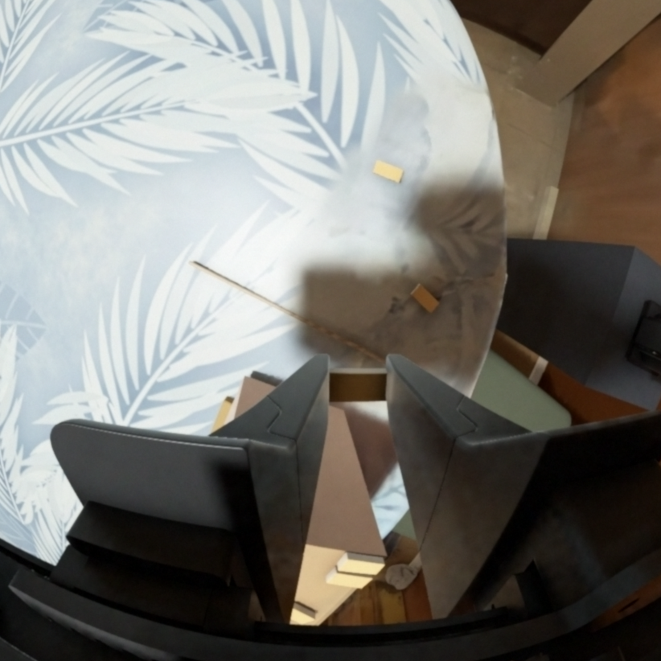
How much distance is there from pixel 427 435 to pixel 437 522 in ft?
0.061

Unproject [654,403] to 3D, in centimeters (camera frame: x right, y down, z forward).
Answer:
(36.5, 8.8, 28.0)

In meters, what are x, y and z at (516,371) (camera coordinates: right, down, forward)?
(0.342, 0.079, 0.594)

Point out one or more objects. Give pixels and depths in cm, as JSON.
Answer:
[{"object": "wooden stick", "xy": [259, 297], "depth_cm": 25.1}]

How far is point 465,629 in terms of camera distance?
3.4cm

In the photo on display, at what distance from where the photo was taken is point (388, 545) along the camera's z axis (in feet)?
4.178

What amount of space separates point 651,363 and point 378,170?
0.307 meters

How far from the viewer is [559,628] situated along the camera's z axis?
2.2cm

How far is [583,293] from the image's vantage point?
0.308 metres

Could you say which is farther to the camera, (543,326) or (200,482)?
(543,326)

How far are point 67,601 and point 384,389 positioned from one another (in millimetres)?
94

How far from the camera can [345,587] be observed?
148 millimetres

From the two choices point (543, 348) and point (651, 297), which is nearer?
point (651, 297)

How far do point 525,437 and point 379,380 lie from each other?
68 millimetres

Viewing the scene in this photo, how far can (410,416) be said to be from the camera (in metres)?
0.080

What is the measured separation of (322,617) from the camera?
15.7 cm

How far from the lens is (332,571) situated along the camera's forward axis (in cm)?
13.8

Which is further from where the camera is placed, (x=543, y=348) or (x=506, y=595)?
(x=543, y=348)
